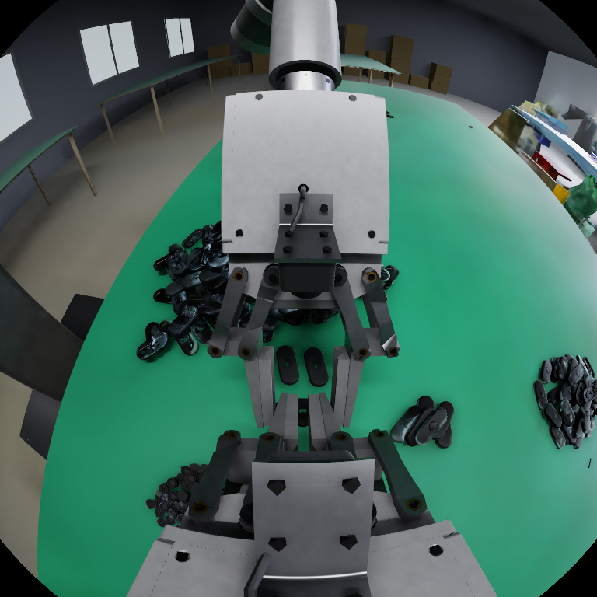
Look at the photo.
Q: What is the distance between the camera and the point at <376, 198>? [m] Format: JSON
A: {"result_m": 0.128}
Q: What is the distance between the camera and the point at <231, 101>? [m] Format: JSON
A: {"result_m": 0.115}
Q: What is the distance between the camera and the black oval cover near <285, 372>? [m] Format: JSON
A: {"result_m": 0.268}
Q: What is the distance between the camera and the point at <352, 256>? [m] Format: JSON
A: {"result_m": 0.144}
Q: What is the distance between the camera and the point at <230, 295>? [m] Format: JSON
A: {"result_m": 0.145}
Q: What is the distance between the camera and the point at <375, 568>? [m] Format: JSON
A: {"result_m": 0.040}
